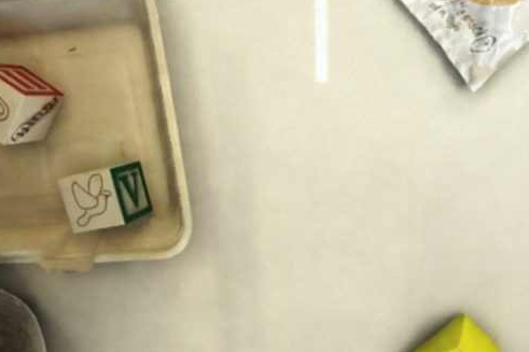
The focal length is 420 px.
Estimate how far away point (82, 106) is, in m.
0.24
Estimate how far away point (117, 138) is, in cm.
24.0
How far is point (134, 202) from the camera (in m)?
0.23
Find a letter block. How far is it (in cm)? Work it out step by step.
Location: (98, 192)
Edges: (98, 169), (112, 225)
Size in pixels = √((112 - 98)² + (225 - 169)²) = 58 px
Physical size ≈ 3.1 cm
Distance from the camera = focal length · physical size / size in pixels = 420 · 3.1 / 58 = 22.4 cm
